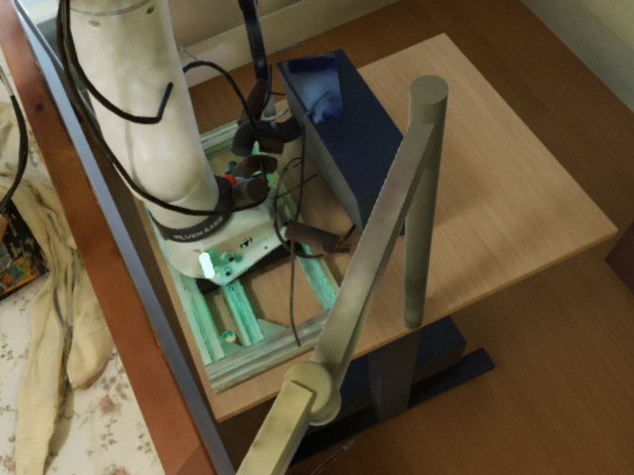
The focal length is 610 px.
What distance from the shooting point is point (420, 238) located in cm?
71.9

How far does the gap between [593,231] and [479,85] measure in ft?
1.21

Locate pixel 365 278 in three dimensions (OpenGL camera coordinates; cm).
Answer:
(3.6, -3.0, -45.6)

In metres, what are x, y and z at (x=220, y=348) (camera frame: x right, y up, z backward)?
(-0.155, -0.177, -0.969)

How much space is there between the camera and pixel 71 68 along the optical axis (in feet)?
6.88

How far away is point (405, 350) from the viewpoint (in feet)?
3.91

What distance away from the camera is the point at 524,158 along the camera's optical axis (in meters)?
1.14

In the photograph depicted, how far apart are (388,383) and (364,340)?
386 mm

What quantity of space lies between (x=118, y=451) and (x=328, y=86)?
2.227 ft

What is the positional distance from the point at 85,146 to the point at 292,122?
2.202 ft

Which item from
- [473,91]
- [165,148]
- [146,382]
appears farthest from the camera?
[473,91]

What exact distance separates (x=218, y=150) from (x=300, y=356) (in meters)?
0.45

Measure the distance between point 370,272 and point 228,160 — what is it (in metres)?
0.79

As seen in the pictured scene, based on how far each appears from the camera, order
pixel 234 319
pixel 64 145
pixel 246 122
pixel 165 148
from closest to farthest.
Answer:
1. pixel 165 148
2. pixel 234 319
3. pixel 246 122
4. pixel 64 145

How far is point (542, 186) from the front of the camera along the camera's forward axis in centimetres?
110.8

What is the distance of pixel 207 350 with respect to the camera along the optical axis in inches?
38.16

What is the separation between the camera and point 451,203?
1106 mm

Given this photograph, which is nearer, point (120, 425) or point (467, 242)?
point (120, 425)

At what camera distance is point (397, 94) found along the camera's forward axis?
1.24 m

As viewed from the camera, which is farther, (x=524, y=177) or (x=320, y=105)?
(x=524, y=177)

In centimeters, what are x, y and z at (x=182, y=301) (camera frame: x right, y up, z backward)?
(-22.6, -10.8, -101.4)

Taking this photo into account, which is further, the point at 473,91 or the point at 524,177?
the point at 473,91

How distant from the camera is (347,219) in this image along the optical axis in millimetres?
1107
